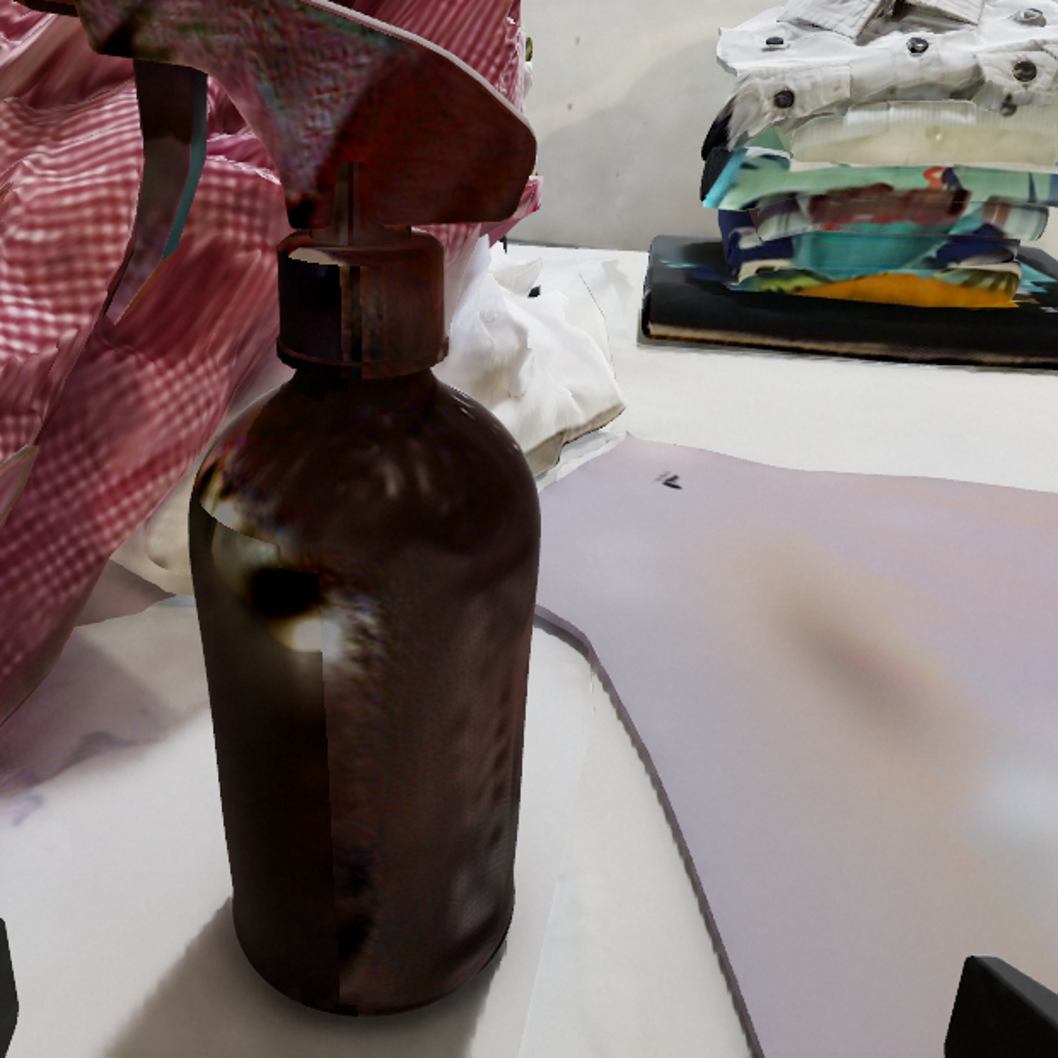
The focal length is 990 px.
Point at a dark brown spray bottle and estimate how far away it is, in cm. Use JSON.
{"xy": [398, 524], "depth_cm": 16.9}
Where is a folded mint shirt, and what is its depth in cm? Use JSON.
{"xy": [748, 188], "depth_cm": 64.9}
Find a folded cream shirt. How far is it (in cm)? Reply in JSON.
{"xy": [915, 123], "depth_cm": 61.1}
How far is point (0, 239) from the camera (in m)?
0.265
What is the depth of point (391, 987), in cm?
21.8
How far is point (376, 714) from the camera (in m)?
0.182
